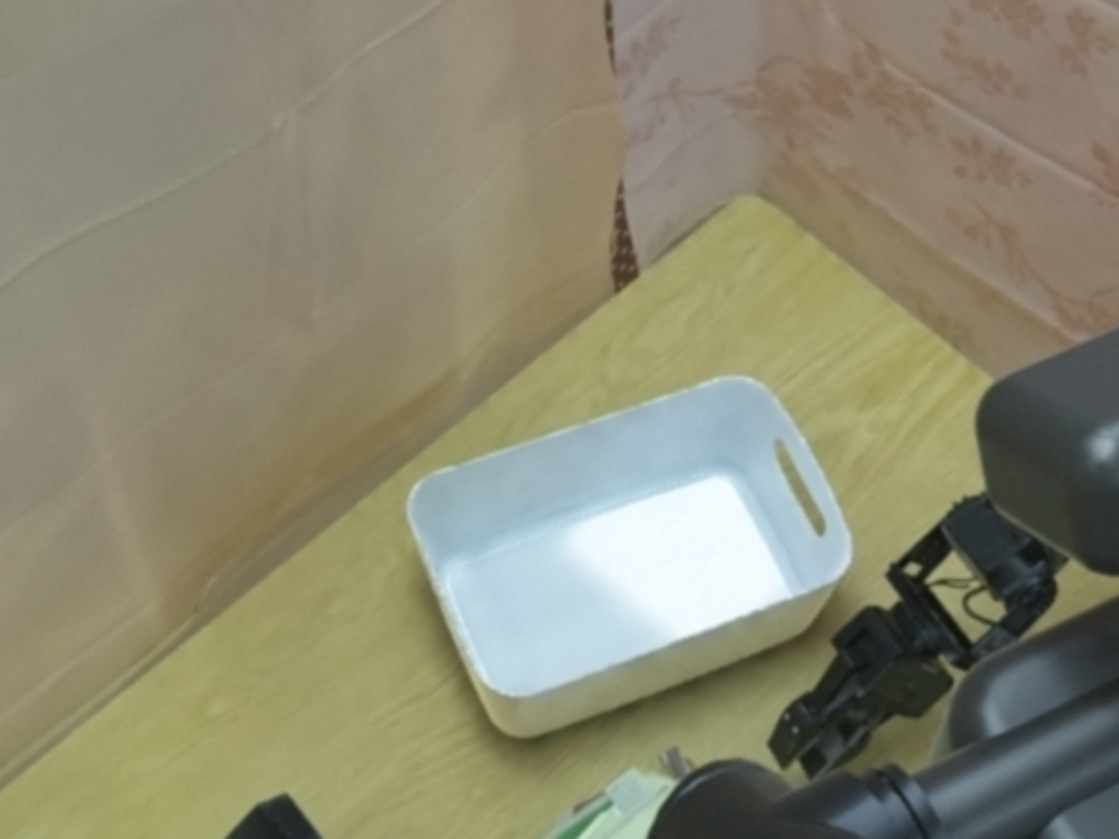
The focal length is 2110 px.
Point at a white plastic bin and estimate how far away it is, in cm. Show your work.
Location: (534, 582)
Opposite edges: (445, 619), (823, 477)
Apparent size = √((823 - 445)² + (619 - 477)²) = 404 px
Real size ≈ 31.7 cm
Distance = focal length × real size / apparent size = 2110 × 31.7 / 404 = 165.6 cm
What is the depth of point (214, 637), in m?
1.618
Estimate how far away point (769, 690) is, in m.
1.666
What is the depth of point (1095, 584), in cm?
176.2
